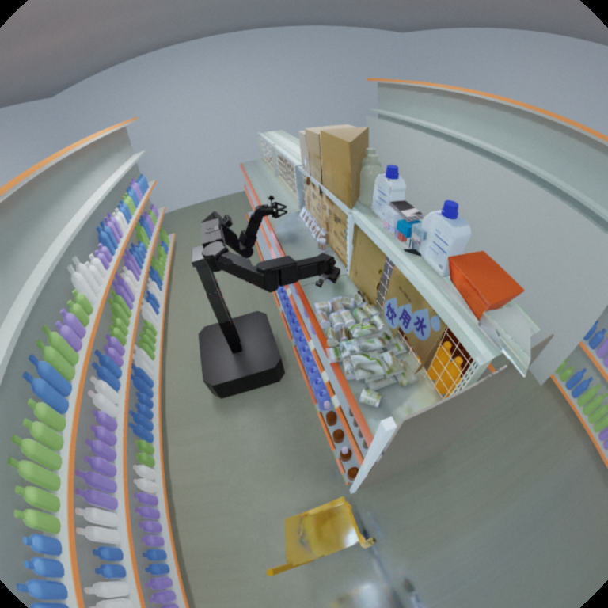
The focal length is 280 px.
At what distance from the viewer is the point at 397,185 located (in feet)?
3.587

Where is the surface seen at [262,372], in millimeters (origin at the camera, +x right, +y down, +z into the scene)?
(-298, 491, 1975)

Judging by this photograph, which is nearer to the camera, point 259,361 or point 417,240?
point 417,240

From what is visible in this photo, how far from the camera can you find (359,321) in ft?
4.248

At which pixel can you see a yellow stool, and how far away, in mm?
[305,533], 1144 mm

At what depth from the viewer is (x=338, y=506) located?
124.1 cm

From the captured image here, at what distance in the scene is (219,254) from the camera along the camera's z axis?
4.238ft

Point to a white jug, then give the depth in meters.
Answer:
(444, 225), 0.839 meters

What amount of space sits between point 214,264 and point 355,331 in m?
0.739

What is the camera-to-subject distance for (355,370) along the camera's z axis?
41.51 inches

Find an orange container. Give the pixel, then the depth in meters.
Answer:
(485, 291), 0.740 meters

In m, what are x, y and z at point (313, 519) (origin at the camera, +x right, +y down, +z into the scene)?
(0.052, 1.143, 1.197)

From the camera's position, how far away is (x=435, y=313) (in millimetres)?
890

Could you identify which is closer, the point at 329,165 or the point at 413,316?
the point at 413,316

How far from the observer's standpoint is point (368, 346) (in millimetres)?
1114

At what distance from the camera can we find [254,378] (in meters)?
1.999

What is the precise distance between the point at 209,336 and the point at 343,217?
145.8cm

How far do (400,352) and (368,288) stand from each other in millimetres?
358

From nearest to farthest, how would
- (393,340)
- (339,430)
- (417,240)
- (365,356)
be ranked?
1. (417,240)
2. (365,356)
3. (393,340)
4. (339,430)

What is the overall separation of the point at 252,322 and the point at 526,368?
199.4cm

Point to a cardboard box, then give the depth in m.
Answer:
(349, 152), 1.125 m
